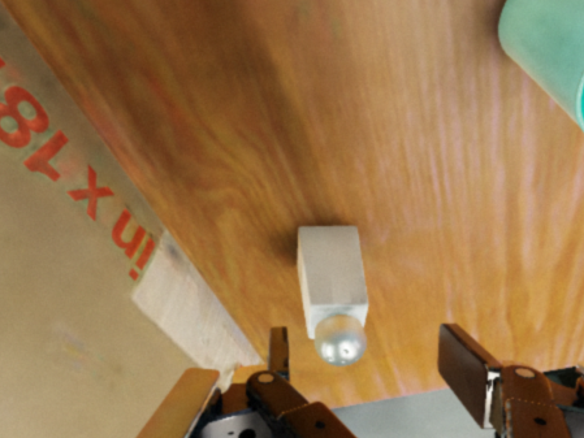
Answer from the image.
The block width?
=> ~3.4cm.
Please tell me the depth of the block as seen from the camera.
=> ~21.1cm.
